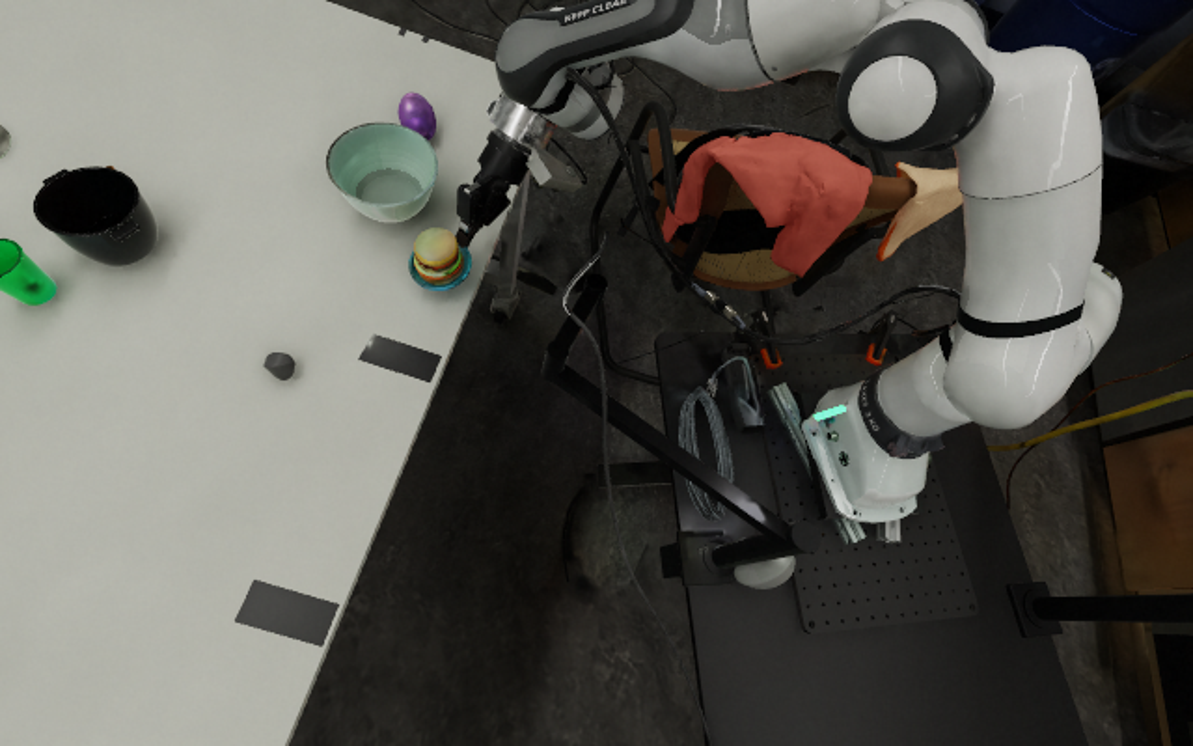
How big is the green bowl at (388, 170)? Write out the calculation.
True size: about 16.1 cm
Edges: (328, 172), (438, 172)
Apparent size = 438 - 328 = 110 px
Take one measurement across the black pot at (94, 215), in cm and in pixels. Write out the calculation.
True size: about 12.1 cm
Edges: (72, 247), (128, 176)
Apparent size = sqrt((128 - 72)^2 + (247 - 176)^2) = 90 px
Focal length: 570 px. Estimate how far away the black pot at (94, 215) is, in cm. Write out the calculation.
Depth = focal length * true size / apparent size = 570 * 12.1 / 90 = 76.6 cm
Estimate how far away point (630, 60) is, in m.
2.29
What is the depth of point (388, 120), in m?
1.01
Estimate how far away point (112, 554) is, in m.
0.69
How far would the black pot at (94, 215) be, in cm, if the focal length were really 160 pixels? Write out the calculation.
Depth = focal length * true size / apparent size = 160 * 12.1 / 90 = 21.5 cm
